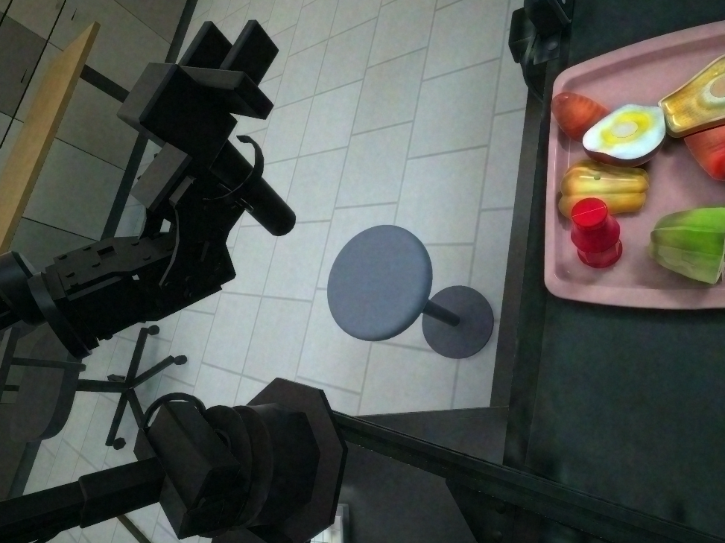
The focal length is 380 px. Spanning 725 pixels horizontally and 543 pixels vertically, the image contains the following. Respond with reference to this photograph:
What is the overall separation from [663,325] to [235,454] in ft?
1.109

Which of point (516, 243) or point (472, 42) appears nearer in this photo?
point (516, 243)

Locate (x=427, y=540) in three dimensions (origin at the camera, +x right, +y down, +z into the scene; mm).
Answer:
(93, 387, 552)

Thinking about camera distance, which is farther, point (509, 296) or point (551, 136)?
point (509, 296)

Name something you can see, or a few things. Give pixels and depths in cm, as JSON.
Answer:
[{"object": "ketchup", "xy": [589, 228], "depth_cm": 24.3}]

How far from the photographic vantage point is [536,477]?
279 mm

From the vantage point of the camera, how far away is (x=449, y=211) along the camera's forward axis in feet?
4.206

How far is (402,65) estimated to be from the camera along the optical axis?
1622 millimetres

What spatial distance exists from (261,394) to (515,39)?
46.5 cm

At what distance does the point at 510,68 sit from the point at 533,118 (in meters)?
0.251

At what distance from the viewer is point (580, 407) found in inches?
11.07

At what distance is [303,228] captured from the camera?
1.680 meters

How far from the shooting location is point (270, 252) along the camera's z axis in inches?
69.51

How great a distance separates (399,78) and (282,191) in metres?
0.725

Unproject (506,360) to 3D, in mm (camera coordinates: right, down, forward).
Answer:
(382, 236, 1025)

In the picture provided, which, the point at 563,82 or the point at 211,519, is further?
the point at 563,82

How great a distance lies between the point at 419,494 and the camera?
0.577 meters

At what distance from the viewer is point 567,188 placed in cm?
30.5
